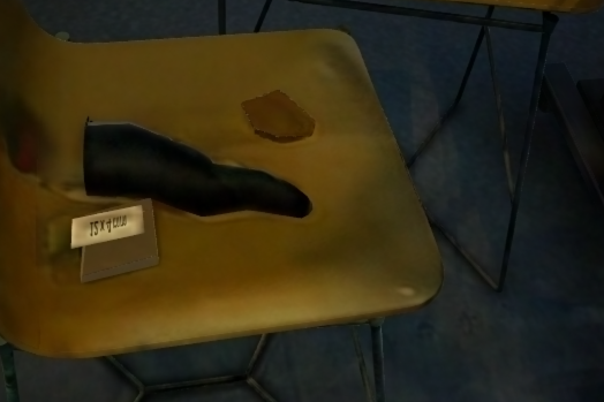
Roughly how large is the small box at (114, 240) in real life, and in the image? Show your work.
Real size ~ 7.1 cm
Opposite edges: (82, 249), (155, 230)
Size in pixels = sqrt((155 - 82)**2 + (249 - 230)**2) = 75 px
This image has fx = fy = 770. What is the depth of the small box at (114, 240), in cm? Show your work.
Depth = focal length * real size / size in pixels = 770 * 7.1 / 75 = 72.9 cm
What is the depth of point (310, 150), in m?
0.872
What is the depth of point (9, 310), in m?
0.628
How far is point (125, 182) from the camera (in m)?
0.796
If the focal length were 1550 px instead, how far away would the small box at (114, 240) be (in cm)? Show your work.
Depth = focal length * real size / size in pixels = 1550 * 7.1 / 75 = 146.7 cm
